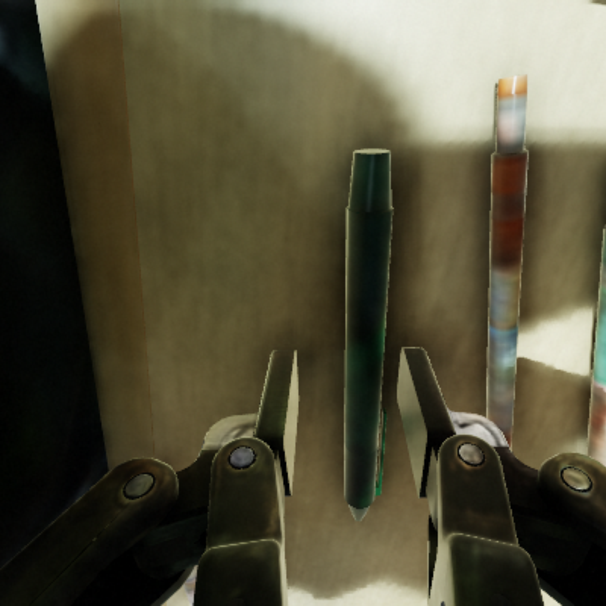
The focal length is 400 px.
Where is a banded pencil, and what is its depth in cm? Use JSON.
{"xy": [505, 178], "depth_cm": 9.8}
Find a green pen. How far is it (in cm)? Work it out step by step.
Location: (361, 300)
Opposite edges: (345, 334), (384, 335)
Span in pixels = √((384 − 345)² + (335 − 334)²) = 39 px
True span ≈ 1.1 cm
Depth = focal length × true span ÷ span in pixels = 400 × 1.1 ÷ 39 = 11.3 cm
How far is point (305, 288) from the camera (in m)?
0.120
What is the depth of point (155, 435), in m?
0.149
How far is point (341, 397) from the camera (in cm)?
13.9
